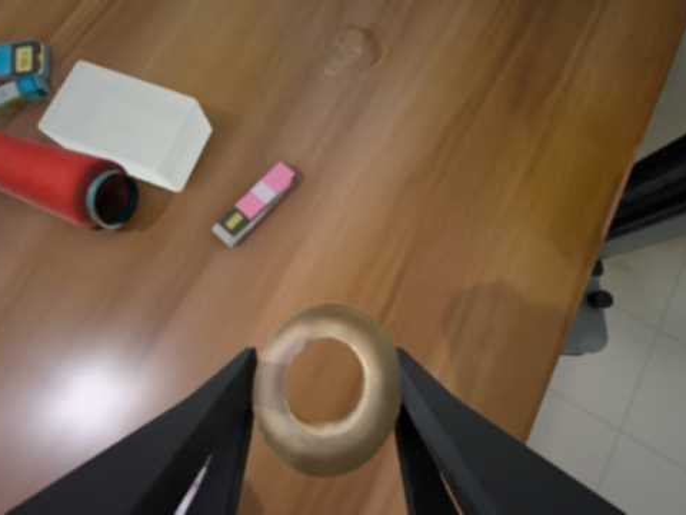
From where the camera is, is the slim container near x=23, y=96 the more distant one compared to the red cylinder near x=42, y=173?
Yes.
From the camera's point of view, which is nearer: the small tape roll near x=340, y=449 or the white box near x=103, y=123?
small tape roll
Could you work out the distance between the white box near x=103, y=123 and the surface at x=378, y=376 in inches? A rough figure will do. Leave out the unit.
10
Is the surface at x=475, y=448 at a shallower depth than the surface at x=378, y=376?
Yes.
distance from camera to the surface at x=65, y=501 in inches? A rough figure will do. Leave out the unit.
2
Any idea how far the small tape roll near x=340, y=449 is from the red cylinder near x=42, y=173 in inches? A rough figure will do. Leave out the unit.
10
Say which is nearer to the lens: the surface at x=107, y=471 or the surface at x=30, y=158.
surface at x=107, y=471
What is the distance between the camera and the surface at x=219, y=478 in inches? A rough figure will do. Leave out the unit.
3
